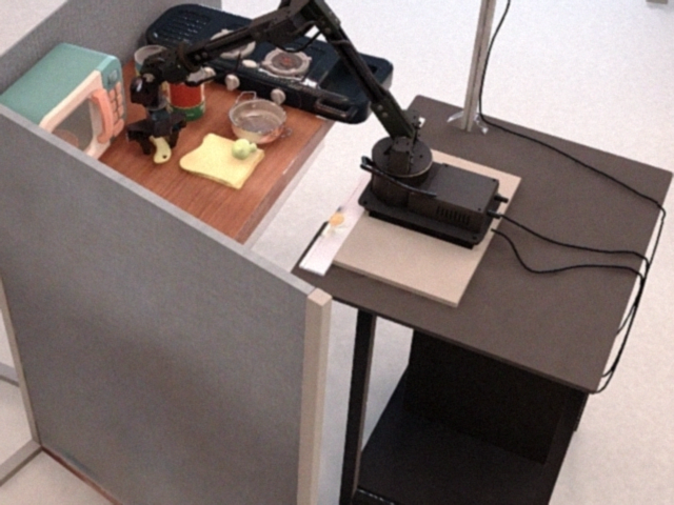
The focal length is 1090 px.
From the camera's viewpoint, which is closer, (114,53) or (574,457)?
(114,53)

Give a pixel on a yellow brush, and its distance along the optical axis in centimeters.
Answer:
(162, 144), 180.3 centimeters

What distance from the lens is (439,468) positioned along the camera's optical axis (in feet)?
6.73

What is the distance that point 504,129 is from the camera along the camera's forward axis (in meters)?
1.92

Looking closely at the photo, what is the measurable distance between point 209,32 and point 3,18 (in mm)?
1593

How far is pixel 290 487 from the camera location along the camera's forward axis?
1660mm

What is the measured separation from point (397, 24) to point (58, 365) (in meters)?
1.89

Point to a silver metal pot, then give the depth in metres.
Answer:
(269, 122), 1.896 metres

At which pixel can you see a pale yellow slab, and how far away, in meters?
(218, 168), 1.788 meters

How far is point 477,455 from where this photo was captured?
2.08 m

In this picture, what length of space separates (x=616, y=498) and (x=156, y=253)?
3.947ft

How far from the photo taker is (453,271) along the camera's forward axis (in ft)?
5.43

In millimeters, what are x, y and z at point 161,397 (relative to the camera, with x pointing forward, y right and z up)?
(1760, -283, -234)

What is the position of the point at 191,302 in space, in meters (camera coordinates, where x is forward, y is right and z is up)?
(1.532, -0.205, -0.070)

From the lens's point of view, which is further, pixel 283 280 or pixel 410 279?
pixel 410 279

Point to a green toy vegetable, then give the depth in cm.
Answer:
[241, 147], 178.8 cm

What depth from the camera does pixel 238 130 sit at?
1.84 meters

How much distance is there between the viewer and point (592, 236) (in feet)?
5.72

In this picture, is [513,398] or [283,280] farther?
[513,398]

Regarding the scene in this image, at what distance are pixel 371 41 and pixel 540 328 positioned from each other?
1941 mm

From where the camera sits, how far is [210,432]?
5.657 feet
